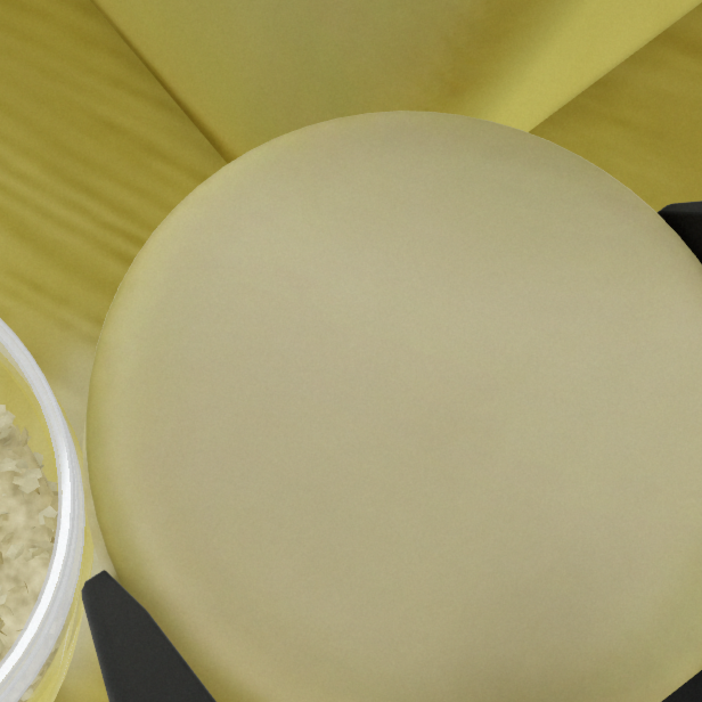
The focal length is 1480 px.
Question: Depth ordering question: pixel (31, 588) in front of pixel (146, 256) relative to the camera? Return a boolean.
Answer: false

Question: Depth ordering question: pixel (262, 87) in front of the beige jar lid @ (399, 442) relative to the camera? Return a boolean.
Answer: false

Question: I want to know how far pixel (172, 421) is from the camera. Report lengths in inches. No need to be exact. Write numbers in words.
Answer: seven inches

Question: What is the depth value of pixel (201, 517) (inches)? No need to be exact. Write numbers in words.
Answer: seven inches

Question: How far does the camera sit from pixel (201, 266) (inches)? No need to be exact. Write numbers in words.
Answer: seven inches

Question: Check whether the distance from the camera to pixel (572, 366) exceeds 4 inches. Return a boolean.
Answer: true

